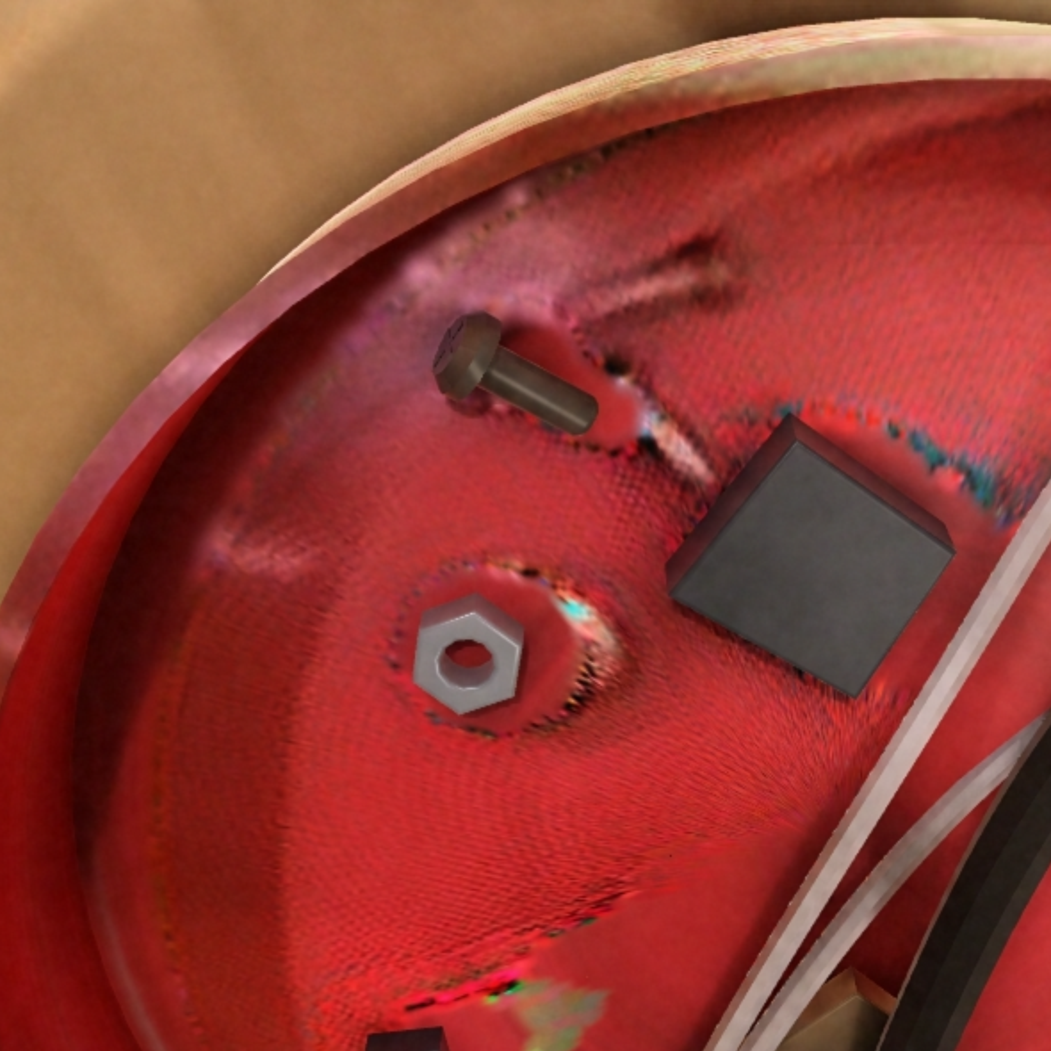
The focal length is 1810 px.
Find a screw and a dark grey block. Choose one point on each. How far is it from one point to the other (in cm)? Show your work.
Screw: pixel (462, 371), depth ≈ 10.4 cm
Dark grey block: pixel (807, 562), depth ≈ 10.7 cm
Gap in the image plane ≈ 2.3 cm
Depth gap = 10.7 - 10.4 = 0.3 cm
Total distance = √(gap in the image plane² + depth gap²) = √(2.3² + 0.3²) = 2.3 cm
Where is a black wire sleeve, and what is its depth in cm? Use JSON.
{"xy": [941, 1002], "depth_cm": 11.5}
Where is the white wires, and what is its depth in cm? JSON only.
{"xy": [996, 597], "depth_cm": 11.0}
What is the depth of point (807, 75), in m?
0.084
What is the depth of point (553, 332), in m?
0.107
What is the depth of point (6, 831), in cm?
11.1
